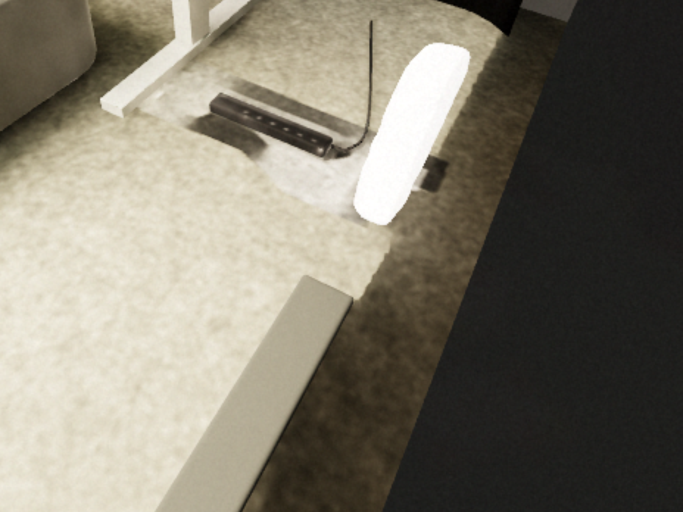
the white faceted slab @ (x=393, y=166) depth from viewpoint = 98.4cm
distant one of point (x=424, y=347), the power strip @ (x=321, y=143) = The power strip @ (x=321, y=143)
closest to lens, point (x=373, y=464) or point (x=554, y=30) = Point (x=373, y=464)
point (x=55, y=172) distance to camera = 116.8cm
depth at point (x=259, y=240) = 113.4cm
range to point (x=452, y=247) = 118.2cm
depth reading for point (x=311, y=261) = 112.1cm
